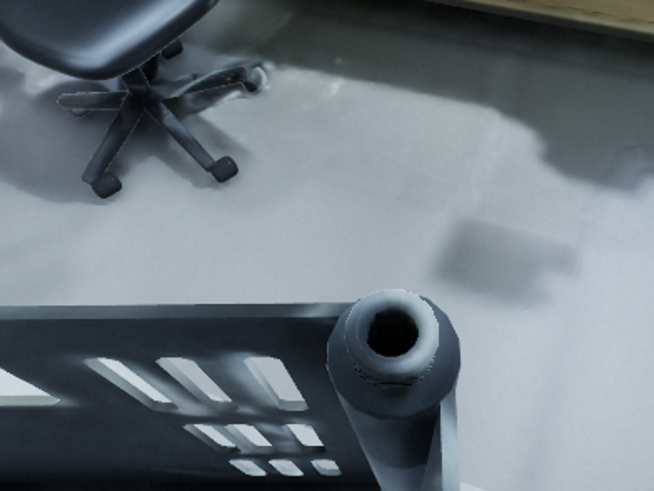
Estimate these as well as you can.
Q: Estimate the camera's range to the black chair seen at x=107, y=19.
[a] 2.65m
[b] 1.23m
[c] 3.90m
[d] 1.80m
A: b
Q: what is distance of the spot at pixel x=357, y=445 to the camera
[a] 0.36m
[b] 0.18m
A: b
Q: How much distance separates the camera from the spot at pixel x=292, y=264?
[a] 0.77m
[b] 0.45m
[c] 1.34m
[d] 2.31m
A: c
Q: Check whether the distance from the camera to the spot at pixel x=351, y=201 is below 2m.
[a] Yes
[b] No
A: a
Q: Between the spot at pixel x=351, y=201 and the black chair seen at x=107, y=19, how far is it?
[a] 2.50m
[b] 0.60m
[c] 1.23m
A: b
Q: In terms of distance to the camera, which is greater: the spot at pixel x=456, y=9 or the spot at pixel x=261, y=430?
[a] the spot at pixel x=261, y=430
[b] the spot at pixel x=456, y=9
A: b
